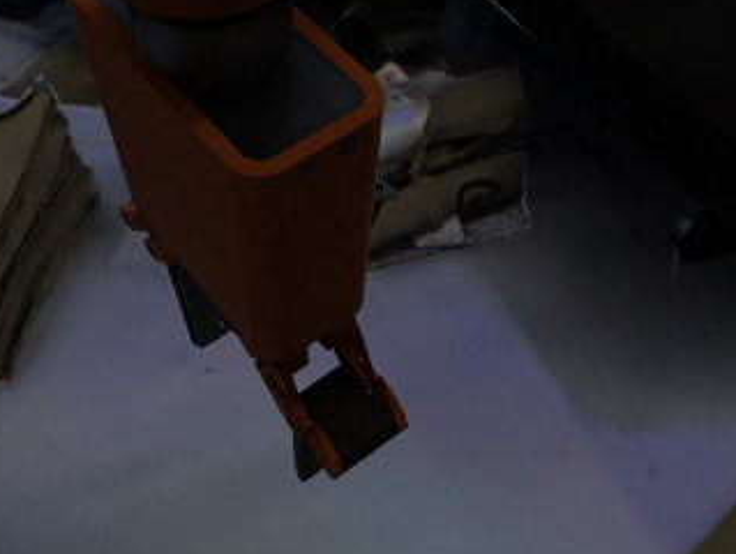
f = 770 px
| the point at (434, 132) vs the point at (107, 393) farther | The point at (434, 132). |
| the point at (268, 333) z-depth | 21.1 cm. |
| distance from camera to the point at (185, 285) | 30.5 cm. |
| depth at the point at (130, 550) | 40.7 cm. |
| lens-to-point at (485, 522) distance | 45.1 cm. |
